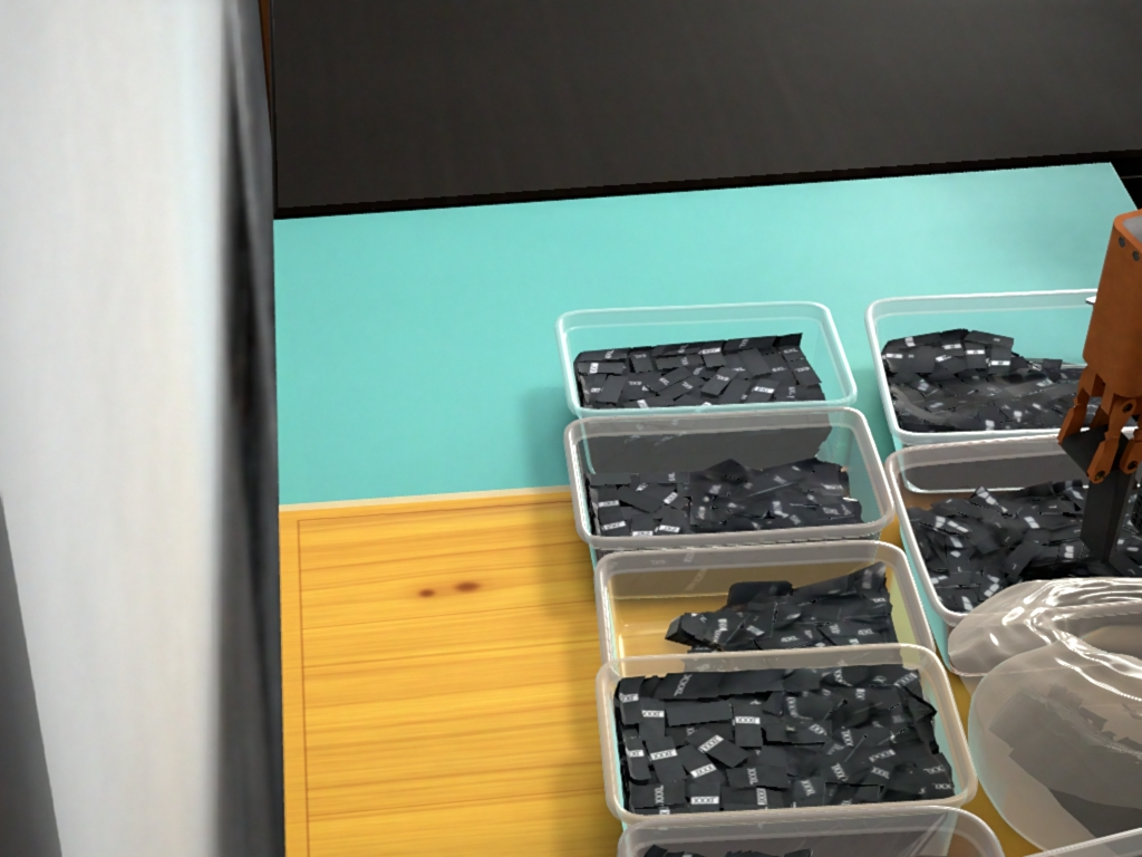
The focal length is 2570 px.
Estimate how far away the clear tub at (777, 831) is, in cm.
111.0
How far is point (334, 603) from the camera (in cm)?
135.6
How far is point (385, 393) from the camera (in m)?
1.541
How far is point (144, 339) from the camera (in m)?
1.109
